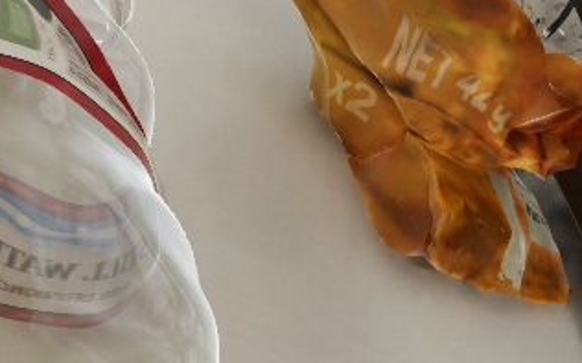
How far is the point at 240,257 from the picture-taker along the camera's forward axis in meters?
0.232

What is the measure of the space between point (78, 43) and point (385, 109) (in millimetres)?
136

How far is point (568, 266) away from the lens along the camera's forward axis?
1.086 ft

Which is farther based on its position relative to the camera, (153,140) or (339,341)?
(153,140)

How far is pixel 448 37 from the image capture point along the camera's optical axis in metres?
0.241

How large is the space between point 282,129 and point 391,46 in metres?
0.057

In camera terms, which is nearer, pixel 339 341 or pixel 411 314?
pixel 339 341

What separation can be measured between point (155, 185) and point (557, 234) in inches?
9.37

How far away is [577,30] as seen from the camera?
288mm

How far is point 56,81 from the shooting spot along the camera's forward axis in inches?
5.86

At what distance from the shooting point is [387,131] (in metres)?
0.286

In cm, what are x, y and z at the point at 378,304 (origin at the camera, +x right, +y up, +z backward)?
(2.8, -4.0, -24.5)

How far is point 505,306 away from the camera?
0.281 metres

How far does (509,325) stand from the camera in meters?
0.273

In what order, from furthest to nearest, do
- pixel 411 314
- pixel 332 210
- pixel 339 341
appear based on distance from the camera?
pixel 332 210 → pixel 411 314 → pixel 339 341

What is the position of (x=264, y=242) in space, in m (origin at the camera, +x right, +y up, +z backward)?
(-0.007, -0.019, -0.242)

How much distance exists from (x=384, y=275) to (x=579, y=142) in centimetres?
8.9
